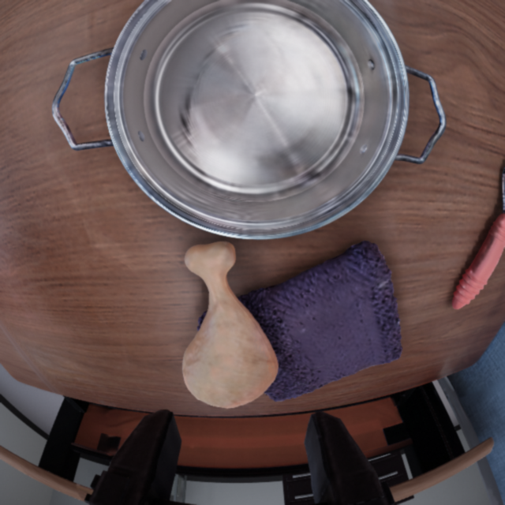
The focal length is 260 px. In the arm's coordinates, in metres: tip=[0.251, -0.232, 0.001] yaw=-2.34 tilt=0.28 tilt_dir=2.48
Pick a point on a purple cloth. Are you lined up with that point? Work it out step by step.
Purple cloth: pixel (359, 318)
Where the gripper would land: (240, 387)
Gap right in the picture ≈ 0.066 m
Gap up in the picture ≈ 0.012 m
Picture right, in the arm's axes = (cos(yaw), sin(yaw)) = (cos(-2.34), sin(-2.34)) = (-0.696, -0.718)
Picture up, in the arm's axes = (-sin(yaw), cos(yaw)) = (0.718, -0.696)
Move = gap right × picture right + gap up × picture up = 0.066 × (-0.696, -0.718) + 0.012 × (0.718, -0.696) = (-0.037, -0.056) m
Goal = tip + move = (0.251, -0.232) + (-0.037, -0.056) = (0.214, -0.288) m
Distance to move = √((-0.037)² + (-0.056)²) = 0.067 m
Lined up (within 0.02 m)? 0.067 ≥ 0.02, so no
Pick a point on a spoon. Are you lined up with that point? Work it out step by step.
Spoon: pixel (463, 297)
Where the gripper would land: (240, 387)
Gap right in the picture ≈ 0.157 m
Gap up in the picture ≈ 0.013 m
Picture right, in the arm's axes = (cos(yaw), sin(yaw)) = (cos(-2.34), sin(-2.34)) = (-0.696, -0.718)
Picture up, in the arm's axes = (-sin(yaw), cos(yaw)) = (0.718, -0.696)
Move = gap right × picture right + gap up × picture up = 0.157 × (-0.696, -0.718) + 0.013 × (0.718, -0.696) = (-0.100, -0.122) m
Goal = tip + move = (0.251, -0.232) + (-0.100, -0.122) = (0.151, -0.354) m
Distance to move = √((-0.100)² + (-0.122)²) = 0.158 m
Lined up (within 0.02 m)? 0.158 ≥ 0.02, so no
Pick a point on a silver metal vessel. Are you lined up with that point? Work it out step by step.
Silver metal vessel: pixel (233, 82)
Where the gripper would land: (240, 387)
Gap right in the picture ≈ 0.001 m
Gap up in the picture ≈ 0.124 m
Picture right, in the arm's axes = (cos(yaw), sin(yaw)) = (cos(-2.34), sin(-2.34)) = (-0.696, -0.718)
Picture up, in the arm's axes = (-sin(yaw), cos(yaw)) = (0.718, -0.696)
Move = gap right × picture right + gap up × picture up = 0.001 × (-0.696, -0.718) + 0.124 × (0.718, -0.696) = (0.088, -0.087) m
Goal = tip + move = (0.251, -0.232) + (0.088, -0.087) = (0.339, -0.319) m
Distance to move = √(0.088² + (-0.087)²) = 0.124 m
Lined up (within 0.02 m)? 0.124 ≥ 0.02, so no
